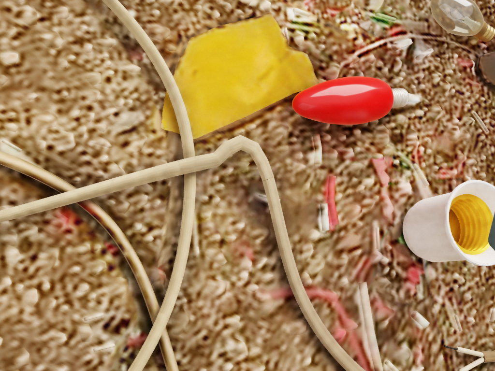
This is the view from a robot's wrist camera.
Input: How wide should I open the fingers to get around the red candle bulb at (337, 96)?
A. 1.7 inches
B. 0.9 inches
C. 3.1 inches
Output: B
